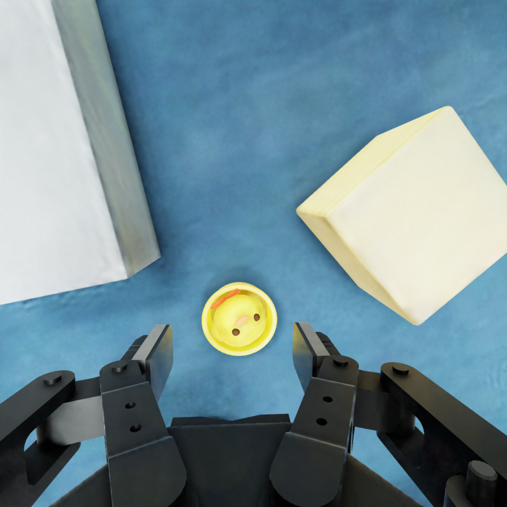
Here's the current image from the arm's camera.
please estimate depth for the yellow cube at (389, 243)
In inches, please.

~5.5 inches.

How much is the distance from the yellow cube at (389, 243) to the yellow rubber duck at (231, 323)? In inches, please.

~3.8 inches.

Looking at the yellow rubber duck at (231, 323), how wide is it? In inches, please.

~1.4 inches.

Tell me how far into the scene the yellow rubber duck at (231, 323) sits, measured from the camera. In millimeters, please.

~183 millimeters.

